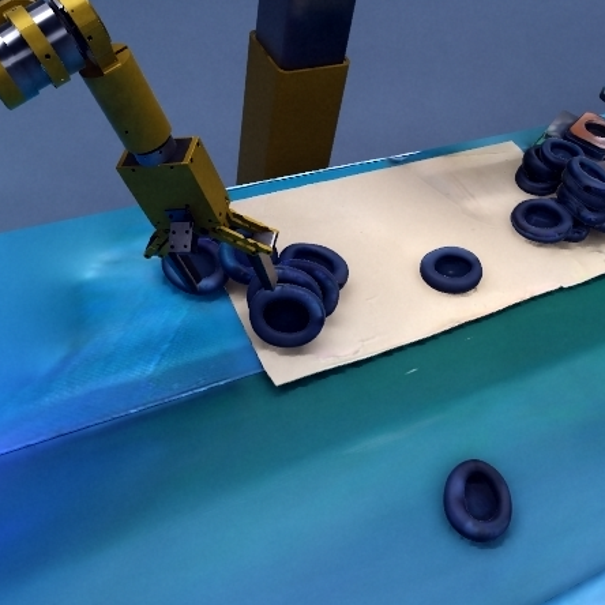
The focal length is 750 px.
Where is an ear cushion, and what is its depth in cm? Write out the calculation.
Location: (286, 319)
Opposite edges: (249, 315), (325, 315)
Size in pixels = 325 − 249 = 76 px
Physical size ≈ 9.8 cm
Distance from the camera = focal length × physical size / size in pixels = 750 × 9.8 / 76 = 96.7 cm
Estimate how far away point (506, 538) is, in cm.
86.4
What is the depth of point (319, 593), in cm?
78.6
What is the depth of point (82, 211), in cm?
212.9
